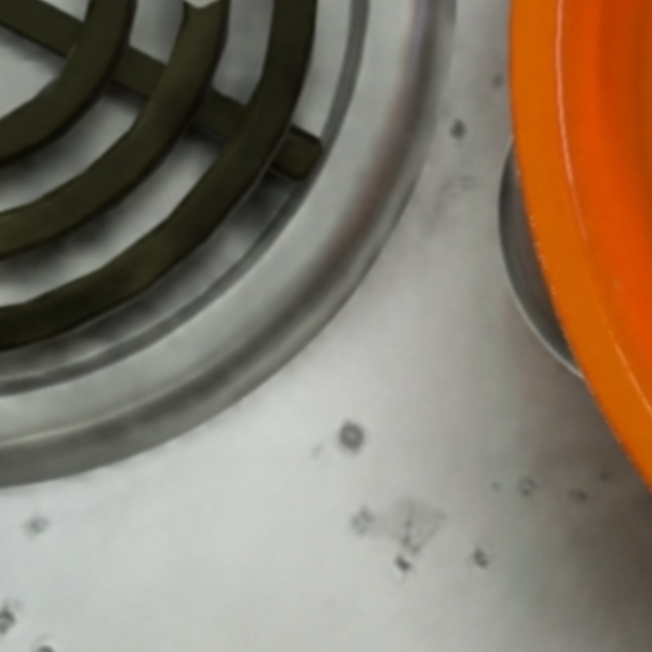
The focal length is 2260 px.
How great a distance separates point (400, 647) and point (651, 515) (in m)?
0.037

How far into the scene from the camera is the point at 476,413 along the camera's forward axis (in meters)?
0.298

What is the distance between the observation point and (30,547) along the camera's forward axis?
300mm

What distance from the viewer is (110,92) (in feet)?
0.968

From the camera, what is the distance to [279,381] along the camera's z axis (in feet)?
0.982

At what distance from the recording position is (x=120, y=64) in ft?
0.950

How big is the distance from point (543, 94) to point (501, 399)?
66 millimetres

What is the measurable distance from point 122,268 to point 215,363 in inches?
0.70

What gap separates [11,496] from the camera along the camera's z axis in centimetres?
30.0

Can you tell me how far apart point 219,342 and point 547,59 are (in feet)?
0.220

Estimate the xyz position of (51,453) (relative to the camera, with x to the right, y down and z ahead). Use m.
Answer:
(-0.035, 0.016, 0.290)

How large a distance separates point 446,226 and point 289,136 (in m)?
0.026

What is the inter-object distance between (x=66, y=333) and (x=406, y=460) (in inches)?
1.90

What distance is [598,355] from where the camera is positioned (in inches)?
9.44

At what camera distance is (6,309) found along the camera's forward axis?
283mm

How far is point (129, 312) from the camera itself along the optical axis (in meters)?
0.294

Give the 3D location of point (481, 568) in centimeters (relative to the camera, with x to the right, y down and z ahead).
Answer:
(2.0, 3.1, 29.7)

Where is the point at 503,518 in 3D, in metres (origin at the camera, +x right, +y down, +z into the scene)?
(0.023, 0.025, 0.297)
